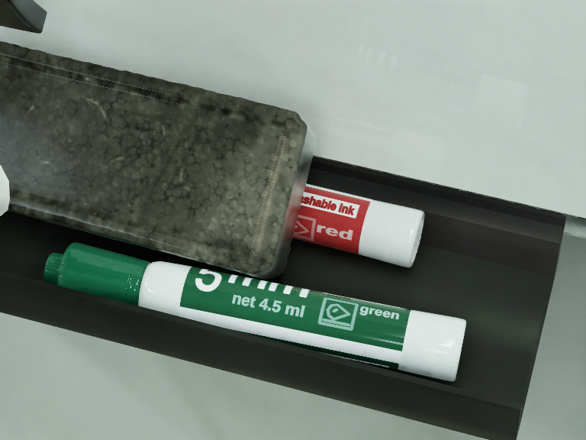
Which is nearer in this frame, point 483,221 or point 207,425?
point 483,221

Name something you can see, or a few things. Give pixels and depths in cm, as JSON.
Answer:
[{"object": "whiteboard eraser", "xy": [252, 153], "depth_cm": 43.3}, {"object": "red marker", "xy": [323, 213], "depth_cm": 45.3}]

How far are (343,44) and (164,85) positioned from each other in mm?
55

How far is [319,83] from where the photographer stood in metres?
0.452

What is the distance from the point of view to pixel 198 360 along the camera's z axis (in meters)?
0.429

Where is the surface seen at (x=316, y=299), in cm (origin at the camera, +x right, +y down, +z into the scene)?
(0.7, 2.3, 42.3)

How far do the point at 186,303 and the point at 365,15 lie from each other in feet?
0.322

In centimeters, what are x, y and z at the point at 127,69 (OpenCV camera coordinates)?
(-5.3, -4.8, 47.1)

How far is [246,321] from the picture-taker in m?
0.423

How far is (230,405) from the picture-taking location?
1.850ft

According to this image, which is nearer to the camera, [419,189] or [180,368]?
[419,189]

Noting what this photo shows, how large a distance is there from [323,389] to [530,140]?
0.098 meters

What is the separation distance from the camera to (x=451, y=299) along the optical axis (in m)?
0.453

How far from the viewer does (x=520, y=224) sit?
18.07 inches

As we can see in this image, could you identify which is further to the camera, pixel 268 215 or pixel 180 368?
pixel 180 368

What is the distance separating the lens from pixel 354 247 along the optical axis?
455 millimetres

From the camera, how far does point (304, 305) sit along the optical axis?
0.421 m
